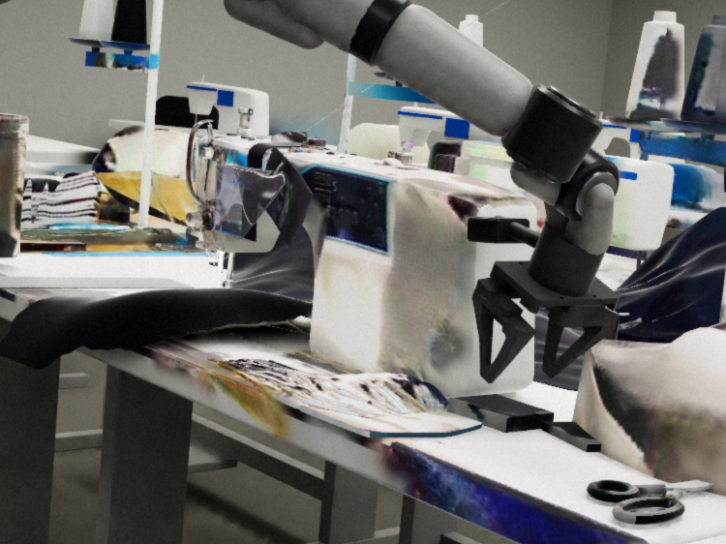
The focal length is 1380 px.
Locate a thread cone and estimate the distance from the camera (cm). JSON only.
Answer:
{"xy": [711, 65], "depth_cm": 145.5}

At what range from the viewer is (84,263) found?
1975 millimetres

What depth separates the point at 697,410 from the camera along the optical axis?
3.621 feet

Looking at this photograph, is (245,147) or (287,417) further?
(245,147)

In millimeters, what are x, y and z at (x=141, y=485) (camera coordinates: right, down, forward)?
(-326, 315, 2059)

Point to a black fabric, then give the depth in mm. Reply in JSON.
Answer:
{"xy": [166, 313], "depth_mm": 1483}

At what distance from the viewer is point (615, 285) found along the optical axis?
2.275 meters

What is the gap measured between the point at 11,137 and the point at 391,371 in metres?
0.736

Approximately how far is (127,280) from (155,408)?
0.912 feet

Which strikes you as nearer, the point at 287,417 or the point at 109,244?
the point at 287,417

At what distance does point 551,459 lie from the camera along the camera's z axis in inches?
45.20

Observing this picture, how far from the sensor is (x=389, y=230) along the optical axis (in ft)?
4.496

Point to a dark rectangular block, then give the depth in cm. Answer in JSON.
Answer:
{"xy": [497, 406], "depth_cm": 125.8}

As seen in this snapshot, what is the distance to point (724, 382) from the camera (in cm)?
111.1

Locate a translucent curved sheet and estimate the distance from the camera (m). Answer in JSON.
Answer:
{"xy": [237, 196], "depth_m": 1.573}

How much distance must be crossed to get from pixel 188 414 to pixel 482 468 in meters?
1.053

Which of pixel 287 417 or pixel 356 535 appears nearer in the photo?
pixel 287 417

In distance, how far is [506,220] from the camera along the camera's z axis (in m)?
1.229

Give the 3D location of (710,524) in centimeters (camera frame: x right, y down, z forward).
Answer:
(25.4, 18.4, 100.8)

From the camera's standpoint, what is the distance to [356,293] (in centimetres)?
141.3

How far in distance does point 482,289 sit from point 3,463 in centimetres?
143.7
